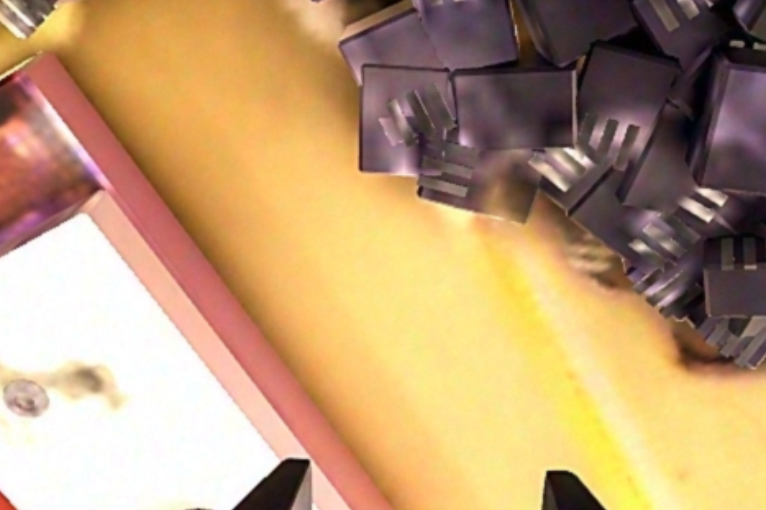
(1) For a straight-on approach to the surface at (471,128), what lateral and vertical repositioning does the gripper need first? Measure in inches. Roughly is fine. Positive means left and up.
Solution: +0, +1
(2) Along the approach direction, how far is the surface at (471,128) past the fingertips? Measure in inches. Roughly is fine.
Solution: 2
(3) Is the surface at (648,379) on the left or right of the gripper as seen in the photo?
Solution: right
